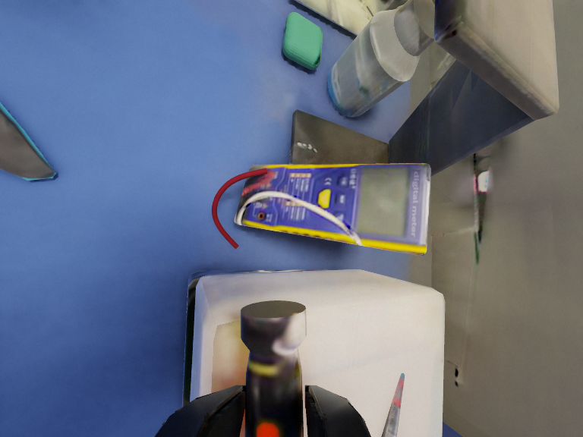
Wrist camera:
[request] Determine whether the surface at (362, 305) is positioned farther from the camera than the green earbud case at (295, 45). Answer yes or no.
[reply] No
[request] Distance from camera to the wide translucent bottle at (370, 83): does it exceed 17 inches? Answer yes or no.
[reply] No
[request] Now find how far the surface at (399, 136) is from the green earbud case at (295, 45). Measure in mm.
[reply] Around 156 millimetres
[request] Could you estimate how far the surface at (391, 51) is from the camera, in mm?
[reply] Around 194 millimetres
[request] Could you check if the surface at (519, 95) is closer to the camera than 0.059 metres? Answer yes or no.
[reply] No
